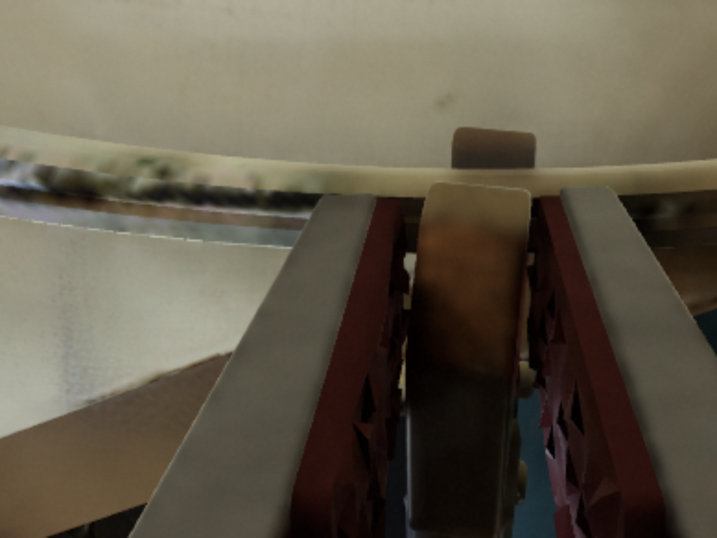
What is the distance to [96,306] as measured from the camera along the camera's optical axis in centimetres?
13.4

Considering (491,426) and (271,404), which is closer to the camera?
(271,404)

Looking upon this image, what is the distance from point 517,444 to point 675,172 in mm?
38

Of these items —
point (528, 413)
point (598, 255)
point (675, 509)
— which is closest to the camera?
point (675, 509)

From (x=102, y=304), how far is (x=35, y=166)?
0.225 ft

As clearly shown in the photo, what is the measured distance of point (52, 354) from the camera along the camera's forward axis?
141 millimetres

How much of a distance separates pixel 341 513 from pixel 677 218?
0.048 m

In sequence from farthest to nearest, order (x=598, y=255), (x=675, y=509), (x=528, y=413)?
(x=528, y=413), (x=598, y=255), (x=675, y=509)

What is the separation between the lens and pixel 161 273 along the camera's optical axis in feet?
0.422

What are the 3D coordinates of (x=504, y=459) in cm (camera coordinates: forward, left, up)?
(6.5, -1.4, -1.7)

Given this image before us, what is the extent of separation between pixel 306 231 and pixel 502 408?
0.075 feet

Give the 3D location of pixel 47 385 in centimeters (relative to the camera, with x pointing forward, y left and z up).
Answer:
(14.5, 5.9, -2.2)

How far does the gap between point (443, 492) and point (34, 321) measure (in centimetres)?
9.6

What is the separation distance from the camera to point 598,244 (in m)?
0.055

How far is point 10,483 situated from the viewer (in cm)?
17.1

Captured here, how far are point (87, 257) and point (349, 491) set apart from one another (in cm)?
10.3

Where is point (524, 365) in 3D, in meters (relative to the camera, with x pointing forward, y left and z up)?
(0.108, -0.026, -0.015)

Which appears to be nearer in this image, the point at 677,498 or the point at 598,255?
the point at 677,498

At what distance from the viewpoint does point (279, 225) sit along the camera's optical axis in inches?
2.76

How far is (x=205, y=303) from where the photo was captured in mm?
131

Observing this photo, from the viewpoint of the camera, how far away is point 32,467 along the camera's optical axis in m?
0.168

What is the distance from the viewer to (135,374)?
0.142 meters

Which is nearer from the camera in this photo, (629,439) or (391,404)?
(629,439)
